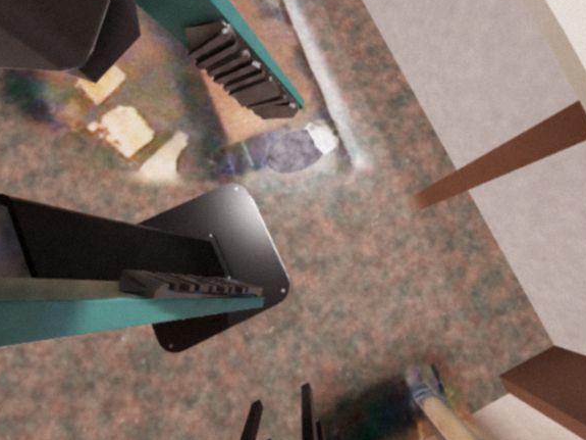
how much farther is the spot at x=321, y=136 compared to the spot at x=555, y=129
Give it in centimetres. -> roughly 77.2 cm
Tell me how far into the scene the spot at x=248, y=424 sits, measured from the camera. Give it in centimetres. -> roughly 94.5 cm
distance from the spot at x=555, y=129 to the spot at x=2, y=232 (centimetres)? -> roughly 94.8 cm
